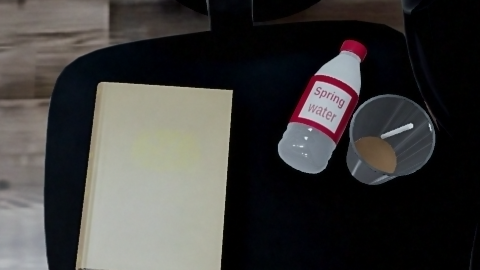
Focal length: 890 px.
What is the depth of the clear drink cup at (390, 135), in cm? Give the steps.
Real size ≈ 9.8 cm
Endpoints: (348, 150), (431, 121)
Size in pixels = √((431 - 348)² + (150 - 121)²) = 88 px
Distance = focal length × real size / size in pixels = 890 × 9.8 / 88 = 99.1 cm
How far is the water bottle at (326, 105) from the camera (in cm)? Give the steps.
Real size ≈ 15.8 cm
Endpoints: (295, 168), (353, 53)
Size in pixels = √((353 - 295)² + (168 - 53)²) = 129 px
Distance = focal length × real size / size in pixels = 890 × 15.8 / 129 = 109.0 cm
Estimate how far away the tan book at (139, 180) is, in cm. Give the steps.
Real size ≈ 16.1 cm
Endpoints: (87, 176), (225, 187)
Size in pixels = √((225 - 87)² + (187 - 176)²) = 138 px
Distance = focal length × real size / size in pixels = 890 × 16.1 / 138 = 103.8 cm
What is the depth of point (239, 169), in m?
1.072
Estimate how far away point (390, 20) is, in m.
1.615
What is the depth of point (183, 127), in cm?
104.0
